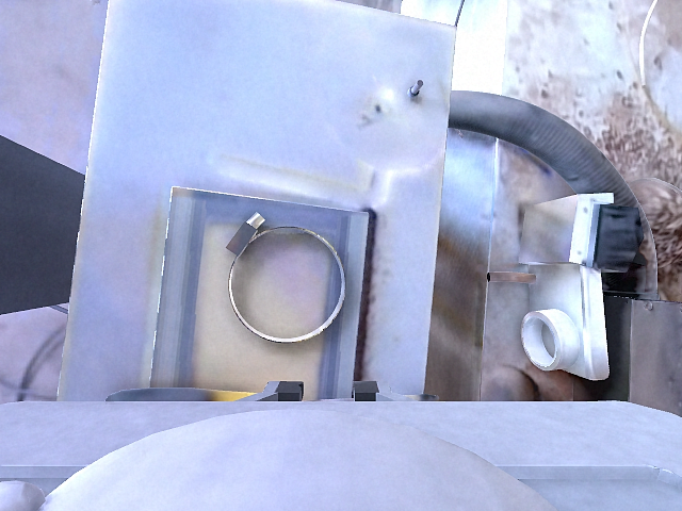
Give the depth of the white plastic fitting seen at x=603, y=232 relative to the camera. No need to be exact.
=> Around 17 inches.
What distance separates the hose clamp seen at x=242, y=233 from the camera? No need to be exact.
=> Depth: 10 inches.
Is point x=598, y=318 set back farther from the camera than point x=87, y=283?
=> Yep
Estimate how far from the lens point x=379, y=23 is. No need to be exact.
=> 12 inches or so.
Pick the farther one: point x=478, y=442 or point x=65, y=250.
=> Point x=65, y=250 is farther.
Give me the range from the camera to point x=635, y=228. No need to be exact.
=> Point x=635, y=228 sits about 17 inches away.
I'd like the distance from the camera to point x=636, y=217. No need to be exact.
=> The depth is 17 inches.
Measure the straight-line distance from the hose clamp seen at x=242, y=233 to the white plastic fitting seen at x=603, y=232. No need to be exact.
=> approx 16 inches
